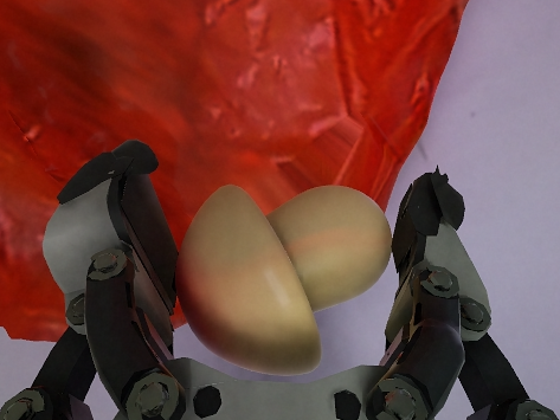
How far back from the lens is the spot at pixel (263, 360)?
Its depth is about 9.2 cm.
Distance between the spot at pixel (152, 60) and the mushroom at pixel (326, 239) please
About 17.4 cm.
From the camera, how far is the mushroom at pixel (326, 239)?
About 10.4 cm from the camera.
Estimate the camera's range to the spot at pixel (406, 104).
Approximately 19.4 cm.
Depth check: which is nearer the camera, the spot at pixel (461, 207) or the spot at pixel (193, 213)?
Going with the spot at pixel (461, 207).
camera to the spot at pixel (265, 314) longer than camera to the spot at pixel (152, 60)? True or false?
False.
